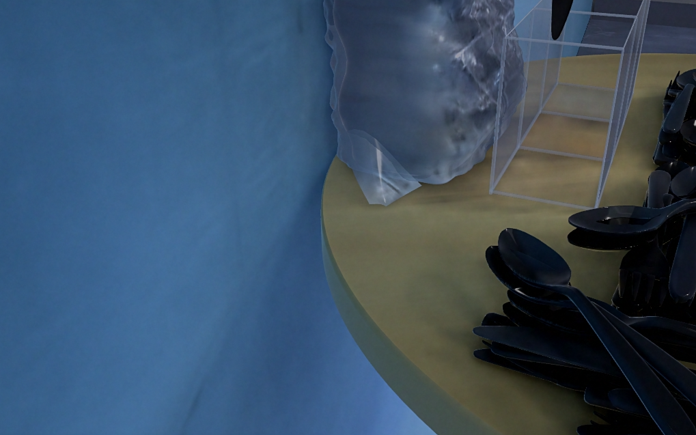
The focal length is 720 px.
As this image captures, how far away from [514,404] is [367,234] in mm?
146

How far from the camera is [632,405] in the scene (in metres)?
0.265

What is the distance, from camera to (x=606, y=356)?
288 mm

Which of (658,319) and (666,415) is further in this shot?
(658,319)

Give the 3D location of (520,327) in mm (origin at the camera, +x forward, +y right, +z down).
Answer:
(306, 73, 47)

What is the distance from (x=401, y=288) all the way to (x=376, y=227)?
2.47 inches

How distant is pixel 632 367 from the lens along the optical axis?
10.17 inches

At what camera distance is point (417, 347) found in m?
0.317

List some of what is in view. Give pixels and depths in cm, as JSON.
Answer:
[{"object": "black knife", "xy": [560, 20], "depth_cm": 41.4}]

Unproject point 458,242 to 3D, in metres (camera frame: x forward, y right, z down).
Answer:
(0.395, 0.061, 0.013)

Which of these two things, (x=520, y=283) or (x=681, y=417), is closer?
(x=681, y=417)

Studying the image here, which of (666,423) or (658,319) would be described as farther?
(658,319)

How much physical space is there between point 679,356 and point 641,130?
11.15 inches

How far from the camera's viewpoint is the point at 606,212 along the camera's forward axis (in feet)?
1.216

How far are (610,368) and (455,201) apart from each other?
0.175m

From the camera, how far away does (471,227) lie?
0.409 meters

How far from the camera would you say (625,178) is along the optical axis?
0.462m

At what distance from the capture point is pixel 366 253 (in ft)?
1.266
